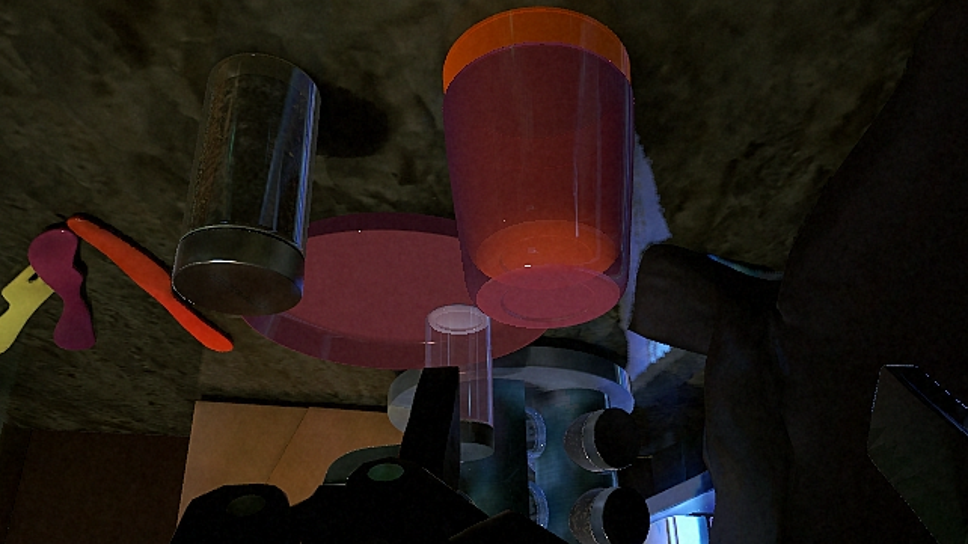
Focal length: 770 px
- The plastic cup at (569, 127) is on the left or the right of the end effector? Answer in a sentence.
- Measured against the claw, the plastic cup at (569, 127) lies left.
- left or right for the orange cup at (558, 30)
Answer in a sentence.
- Relative to the gripper, the orange cup at (558, 30) is on the left.
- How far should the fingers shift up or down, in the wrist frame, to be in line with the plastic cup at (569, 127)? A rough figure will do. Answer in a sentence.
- In the gripper frame, the vertical correction needed to align with the plastic cup at (569, 127) is 4 cm up.
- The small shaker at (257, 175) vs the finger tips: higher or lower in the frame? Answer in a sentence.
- In the frame, the small shaker at (257, 175) appears higher than the finger tips.
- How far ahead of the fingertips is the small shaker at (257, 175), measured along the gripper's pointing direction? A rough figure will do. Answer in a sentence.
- Measured along the approach axis, the fingertips are short of the small shaker at (257, 175) by 12 cm.
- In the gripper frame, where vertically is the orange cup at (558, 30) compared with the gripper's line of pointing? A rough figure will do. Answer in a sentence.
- The up/down move of the end effector in its own frame that lines it up with the orange cup at (558, 30) is 7 cm up.
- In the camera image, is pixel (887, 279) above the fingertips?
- Yes.
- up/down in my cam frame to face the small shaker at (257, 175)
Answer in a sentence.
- To point right at the small shaker at (257, 175), the image-frame shift for the gripper is up.
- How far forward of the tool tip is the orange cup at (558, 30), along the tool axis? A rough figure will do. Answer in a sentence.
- The forward offset of the orange cup at (558, 30) from the gripper's fingertips along the approach axis is 14 cm.
